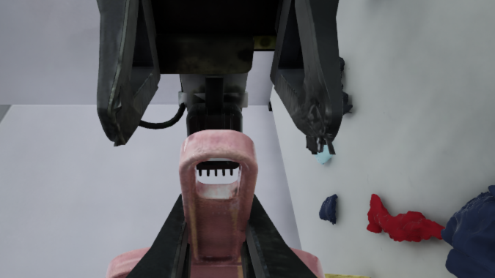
What forward distance along the gripper's pointing direction separates the fingertips from the red scrap at <417, 227>?

0.071 m

Where is the red scrap at <417, 227> left-right relative to the gripper fingers, and how far?

right by 0.173 m

